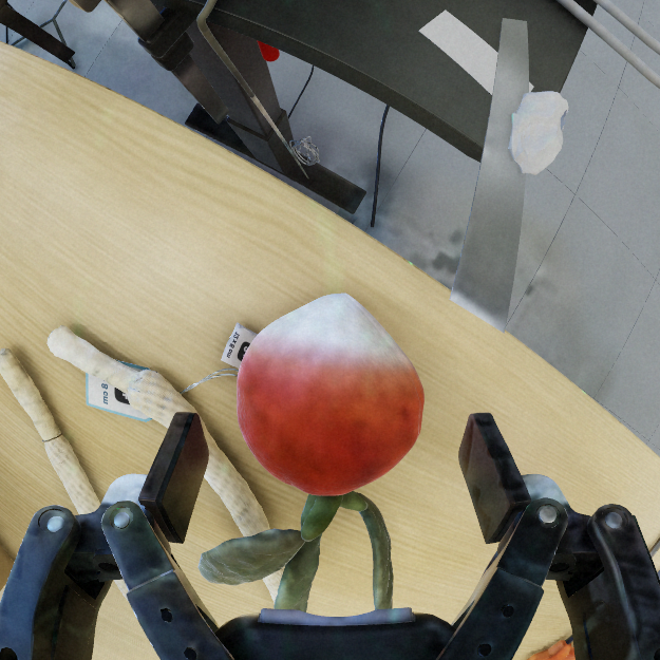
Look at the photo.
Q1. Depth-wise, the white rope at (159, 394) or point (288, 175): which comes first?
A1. the white rope at (159, 394)

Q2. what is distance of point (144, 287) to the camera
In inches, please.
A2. 7.1 inches

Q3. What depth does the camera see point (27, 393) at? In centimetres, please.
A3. 17.7 centimetres

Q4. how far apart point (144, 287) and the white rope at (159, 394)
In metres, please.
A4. 0.055 metres

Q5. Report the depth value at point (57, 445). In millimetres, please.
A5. 187 millimetres

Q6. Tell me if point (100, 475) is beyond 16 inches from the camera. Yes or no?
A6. no

